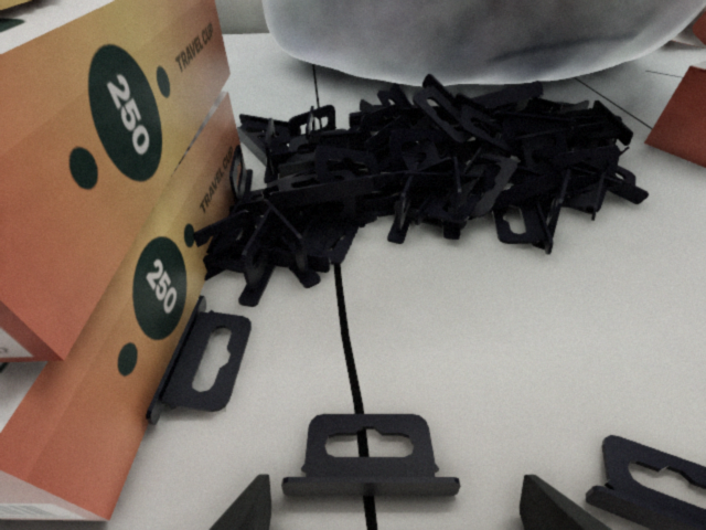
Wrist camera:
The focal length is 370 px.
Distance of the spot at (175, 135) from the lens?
about 0.143 metres
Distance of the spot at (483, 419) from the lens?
about 0.130 metres
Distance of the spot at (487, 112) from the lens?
about 0.221 metres
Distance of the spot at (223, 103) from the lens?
about 0.198 metres
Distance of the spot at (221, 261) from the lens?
about 0.179 metres
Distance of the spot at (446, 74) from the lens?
about 0.312 metres
